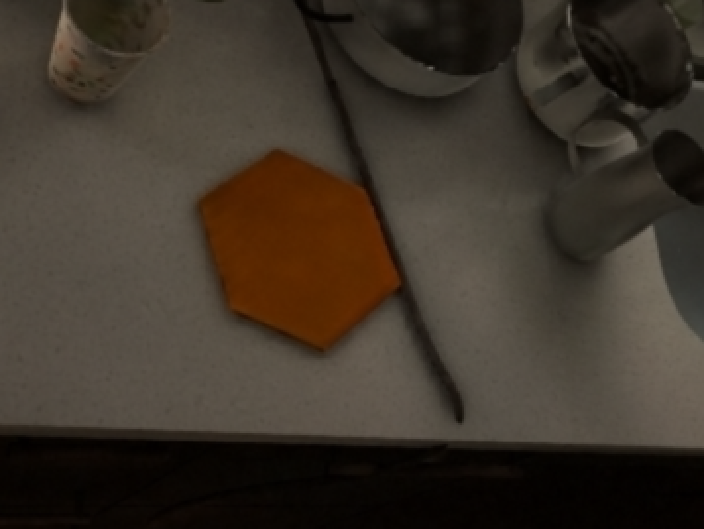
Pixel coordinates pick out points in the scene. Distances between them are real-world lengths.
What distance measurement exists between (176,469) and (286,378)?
0.868 feet

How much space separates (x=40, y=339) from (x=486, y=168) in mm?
507

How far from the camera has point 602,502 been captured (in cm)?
167.5

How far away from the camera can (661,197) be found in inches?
41.78

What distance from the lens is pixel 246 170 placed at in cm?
102.0

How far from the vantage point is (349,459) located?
1.19 metres

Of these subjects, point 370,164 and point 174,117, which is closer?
point 174,117

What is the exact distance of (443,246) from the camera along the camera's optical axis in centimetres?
110.4

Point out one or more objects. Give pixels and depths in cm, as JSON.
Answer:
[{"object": "pan", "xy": [437, 10], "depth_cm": 120.8}, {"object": "orange trivet", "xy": [292, 268], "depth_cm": 100.7}, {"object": "metal pot", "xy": [569, 50], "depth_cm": 114.4}, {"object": "cup", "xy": [132, 10], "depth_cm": 94.4}]

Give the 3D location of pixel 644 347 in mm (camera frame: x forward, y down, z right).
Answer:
(1183, 88, 312)

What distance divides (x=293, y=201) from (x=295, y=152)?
56mm

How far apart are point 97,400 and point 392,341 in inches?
11.23

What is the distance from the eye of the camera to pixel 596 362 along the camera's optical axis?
1.15 metres

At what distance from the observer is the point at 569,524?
191.1 centimetres

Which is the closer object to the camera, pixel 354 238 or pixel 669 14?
pixel 354 238

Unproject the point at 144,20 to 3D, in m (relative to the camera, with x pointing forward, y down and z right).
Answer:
(0.941, -0.207, -0.176)

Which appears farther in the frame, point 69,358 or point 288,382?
point 288,382

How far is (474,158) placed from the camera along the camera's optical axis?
3.819 ft
